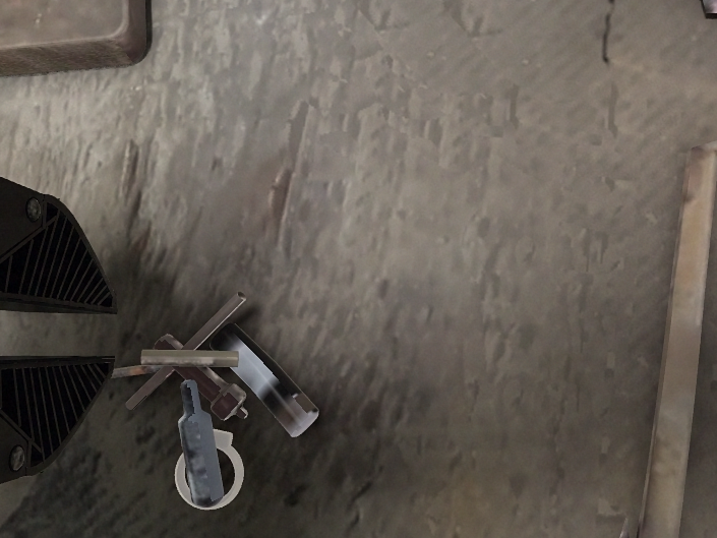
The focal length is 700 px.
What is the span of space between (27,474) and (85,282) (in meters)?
0.05

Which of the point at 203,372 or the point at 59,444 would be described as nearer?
the point at 59,444

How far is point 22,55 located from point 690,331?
9.02 inches

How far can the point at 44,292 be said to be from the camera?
0.15 meters

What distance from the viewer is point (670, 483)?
0.689 feet

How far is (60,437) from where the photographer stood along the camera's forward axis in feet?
0.53

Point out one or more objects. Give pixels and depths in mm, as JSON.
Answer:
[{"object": "battery", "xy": [277, 386], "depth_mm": 215}, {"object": "long thin tan strip", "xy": [693, 266], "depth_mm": 216}, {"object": "short beige rod", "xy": [210, 355], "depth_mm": 212}, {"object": "small blue-grey cylinder", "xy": [205, 485], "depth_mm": 210}]

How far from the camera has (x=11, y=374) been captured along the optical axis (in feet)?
0.46

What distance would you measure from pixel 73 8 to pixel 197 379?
0.410 ft

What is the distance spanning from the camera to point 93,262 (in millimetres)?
177

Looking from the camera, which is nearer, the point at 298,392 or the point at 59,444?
the point at 59,444

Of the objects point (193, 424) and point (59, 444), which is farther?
point (193, 424)

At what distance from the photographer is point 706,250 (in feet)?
0.71

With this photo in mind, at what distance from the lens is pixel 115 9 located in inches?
8.76

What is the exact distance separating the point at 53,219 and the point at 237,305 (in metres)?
0.07

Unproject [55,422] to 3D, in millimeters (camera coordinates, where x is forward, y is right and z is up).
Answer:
(157, -68, -35)

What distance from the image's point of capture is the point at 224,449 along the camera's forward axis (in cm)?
21.8

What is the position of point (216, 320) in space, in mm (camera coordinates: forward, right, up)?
(213, -43, -16)
